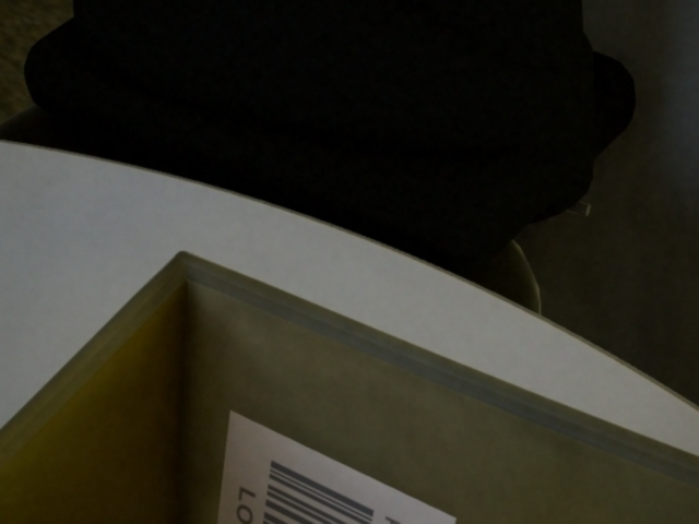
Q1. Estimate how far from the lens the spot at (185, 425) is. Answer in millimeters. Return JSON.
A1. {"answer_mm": 356}

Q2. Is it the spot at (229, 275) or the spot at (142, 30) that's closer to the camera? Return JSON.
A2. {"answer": "spot at (229, 275)"}

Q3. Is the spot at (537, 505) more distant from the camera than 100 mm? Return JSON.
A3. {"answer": true}

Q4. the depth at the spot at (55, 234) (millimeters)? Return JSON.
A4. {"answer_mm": 761}

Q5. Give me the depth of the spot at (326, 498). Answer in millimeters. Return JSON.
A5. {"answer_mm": 340}

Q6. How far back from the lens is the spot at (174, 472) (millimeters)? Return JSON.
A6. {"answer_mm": 359}

